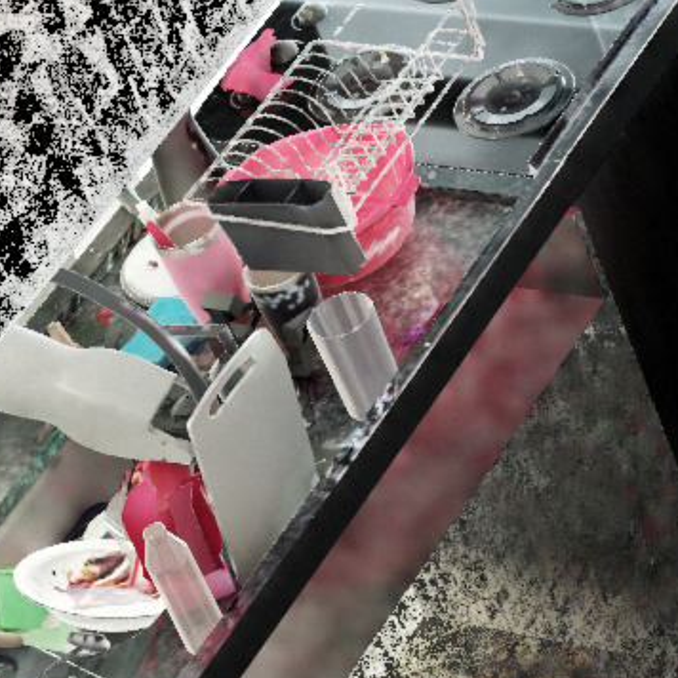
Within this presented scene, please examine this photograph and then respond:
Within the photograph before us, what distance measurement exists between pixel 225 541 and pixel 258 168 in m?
0.708

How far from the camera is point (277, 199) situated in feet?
15.197

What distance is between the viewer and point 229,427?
437.8 cm

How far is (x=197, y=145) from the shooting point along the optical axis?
16.589 ft

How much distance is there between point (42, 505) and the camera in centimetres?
485.1

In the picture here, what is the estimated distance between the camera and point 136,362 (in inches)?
184.79

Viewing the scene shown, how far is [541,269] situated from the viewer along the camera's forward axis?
4.989 metres

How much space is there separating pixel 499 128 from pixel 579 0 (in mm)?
255

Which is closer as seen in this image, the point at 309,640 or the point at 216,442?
the point at 216,442

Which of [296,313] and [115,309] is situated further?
[296,313]

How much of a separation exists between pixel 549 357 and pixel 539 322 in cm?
7.2

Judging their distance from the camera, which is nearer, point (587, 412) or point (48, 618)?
point (48, 618)

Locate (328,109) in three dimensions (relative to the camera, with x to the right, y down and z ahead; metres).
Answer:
(-0.014, -0.297, 5.142)

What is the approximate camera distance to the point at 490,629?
18.564 feet

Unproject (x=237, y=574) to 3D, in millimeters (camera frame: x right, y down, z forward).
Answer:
(-114, 264, 4467)

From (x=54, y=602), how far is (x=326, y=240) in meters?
0.543

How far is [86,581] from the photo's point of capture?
15.564 feet
